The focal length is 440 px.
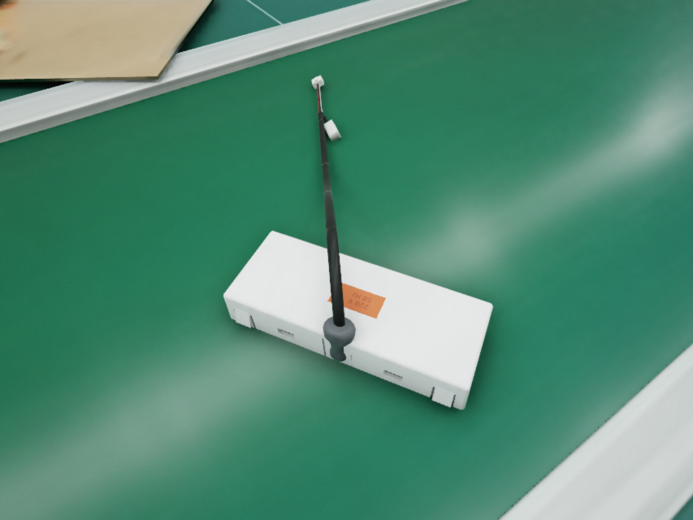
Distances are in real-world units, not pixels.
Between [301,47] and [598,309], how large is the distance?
0.360 m

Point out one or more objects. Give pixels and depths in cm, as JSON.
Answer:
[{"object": "black cable", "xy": [331, 257], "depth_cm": 20.0}, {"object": "white rectangular box", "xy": [268, 288], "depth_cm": 22.8}]

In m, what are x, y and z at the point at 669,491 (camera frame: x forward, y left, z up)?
(0.178, -0.137, -0.098)

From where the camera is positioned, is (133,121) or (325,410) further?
(133,121)

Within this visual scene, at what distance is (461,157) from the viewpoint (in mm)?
328

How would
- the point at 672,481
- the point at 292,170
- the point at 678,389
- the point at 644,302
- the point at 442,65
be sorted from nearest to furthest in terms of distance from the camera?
the point at 672,481, the point at 678,389, the point at 644,302, the point at 292,170, the point at 442,65

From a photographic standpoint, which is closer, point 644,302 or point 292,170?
point 644,302

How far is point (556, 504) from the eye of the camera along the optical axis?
17.7cm

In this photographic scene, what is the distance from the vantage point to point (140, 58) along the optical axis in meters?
0.404

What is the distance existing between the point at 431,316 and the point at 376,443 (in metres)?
0.065

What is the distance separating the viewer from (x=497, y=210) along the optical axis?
29.2 centimetres

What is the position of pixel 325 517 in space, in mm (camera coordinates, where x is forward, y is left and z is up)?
(183, 9, -108)

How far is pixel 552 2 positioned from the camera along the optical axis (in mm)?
502

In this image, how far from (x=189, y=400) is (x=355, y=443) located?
0.275 feet

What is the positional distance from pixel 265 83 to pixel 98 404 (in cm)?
29.8

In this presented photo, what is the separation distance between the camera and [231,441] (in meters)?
0.204

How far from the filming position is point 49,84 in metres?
0.402

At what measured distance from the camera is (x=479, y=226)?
11.15 inches
